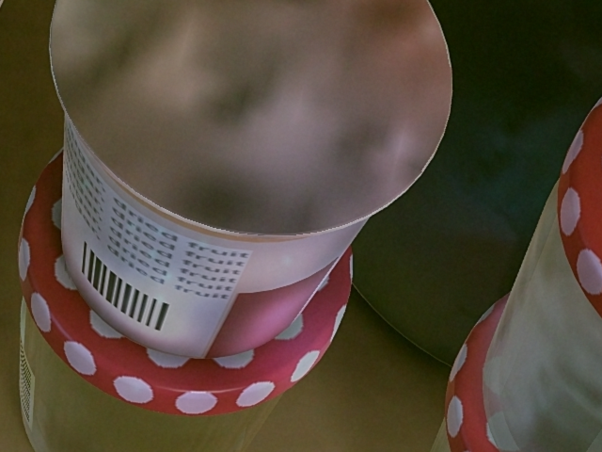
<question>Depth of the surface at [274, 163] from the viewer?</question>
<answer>Approximately 55.0 centimeters</answer>
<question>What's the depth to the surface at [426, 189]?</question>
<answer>Approximately 67.9 centimeters</answer>
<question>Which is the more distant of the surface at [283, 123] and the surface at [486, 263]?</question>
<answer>The surface at [486, 263]</answer>
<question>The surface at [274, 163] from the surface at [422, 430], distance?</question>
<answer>Approximately 18.8 centimeters</answer>
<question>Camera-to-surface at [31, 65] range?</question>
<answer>Approximately 75.3 centimeters</answer>
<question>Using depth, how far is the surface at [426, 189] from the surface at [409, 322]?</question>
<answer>Approximately 5.7 centimeters</answer>
